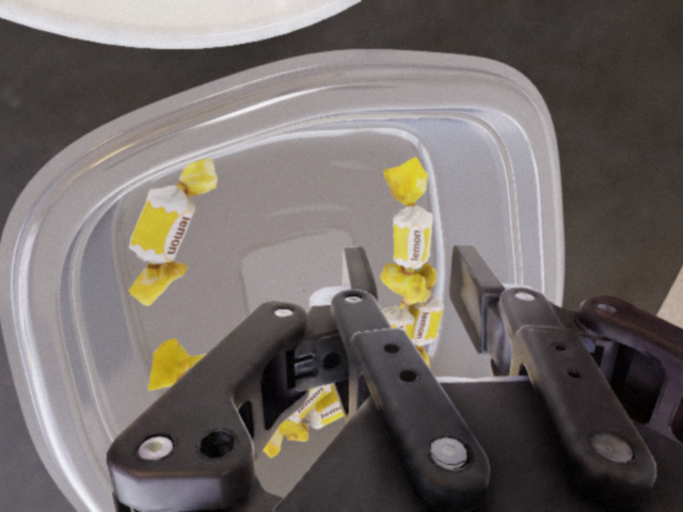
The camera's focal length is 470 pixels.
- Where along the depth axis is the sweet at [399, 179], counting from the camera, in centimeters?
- 18.4 cm.
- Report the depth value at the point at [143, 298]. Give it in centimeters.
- 16.0 cm.
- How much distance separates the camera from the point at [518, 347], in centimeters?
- 10.7 cm.
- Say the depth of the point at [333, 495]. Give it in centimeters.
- 7.3 cm.
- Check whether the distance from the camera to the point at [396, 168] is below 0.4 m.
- Yes.
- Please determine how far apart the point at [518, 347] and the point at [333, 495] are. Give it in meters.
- 0.056 m.
